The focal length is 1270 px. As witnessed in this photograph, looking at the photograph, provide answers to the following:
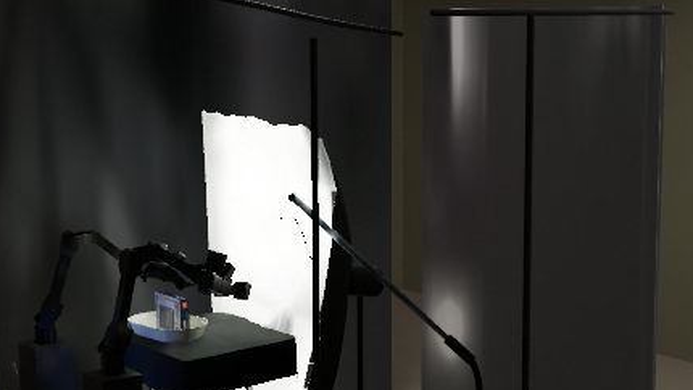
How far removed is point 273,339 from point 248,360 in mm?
150

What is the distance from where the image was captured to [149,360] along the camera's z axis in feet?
14.248

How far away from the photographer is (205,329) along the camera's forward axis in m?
4.602

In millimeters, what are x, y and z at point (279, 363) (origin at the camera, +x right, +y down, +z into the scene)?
(-233, 586, 4433)

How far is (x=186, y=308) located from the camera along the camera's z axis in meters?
4.448

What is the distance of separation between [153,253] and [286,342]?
2.094 feet

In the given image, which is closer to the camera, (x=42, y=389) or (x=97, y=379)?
(x=97, y=379)

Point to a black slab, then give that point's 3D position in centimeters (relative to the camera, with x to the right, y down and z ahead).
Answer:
[248,348], at (-33.2, 52.5, 434.1)

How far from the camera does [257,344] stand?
14.414 ft

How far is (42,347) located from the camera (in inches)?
172.34

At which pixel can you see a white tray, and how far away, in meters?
(144, 324), 4.619 meters

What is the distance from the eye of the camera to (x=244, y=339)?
4460 millimetres

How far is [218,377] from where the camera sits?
4.264m

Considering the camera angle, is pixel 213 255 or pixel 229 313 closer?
pixel 213 255

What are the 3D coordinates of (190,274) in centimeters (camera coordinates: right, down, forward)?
(-50.9, 26.1, 417.0)

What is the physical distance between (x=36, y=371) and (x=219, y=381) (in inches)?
25.34

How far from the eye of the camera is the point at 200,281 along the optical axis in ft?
13.742

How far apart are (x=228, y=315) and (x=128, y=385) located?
2.818 ft

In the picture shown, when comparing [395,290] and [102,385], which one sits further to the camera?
[395,290]
